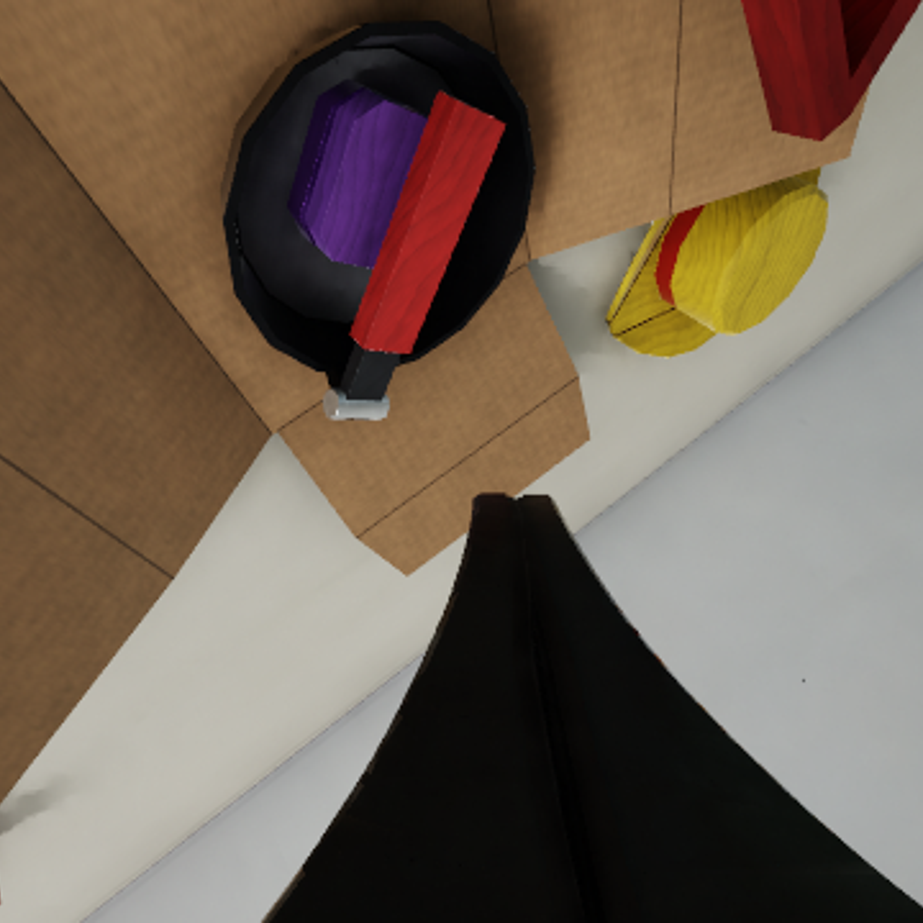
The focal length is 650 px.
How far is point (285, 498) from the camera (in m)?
0.273
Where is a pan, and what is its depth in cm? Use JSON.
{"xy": [301, 301], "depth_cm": 21.1}
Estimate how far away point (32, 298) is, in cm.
15.5
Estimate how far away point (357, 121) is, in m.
0.165
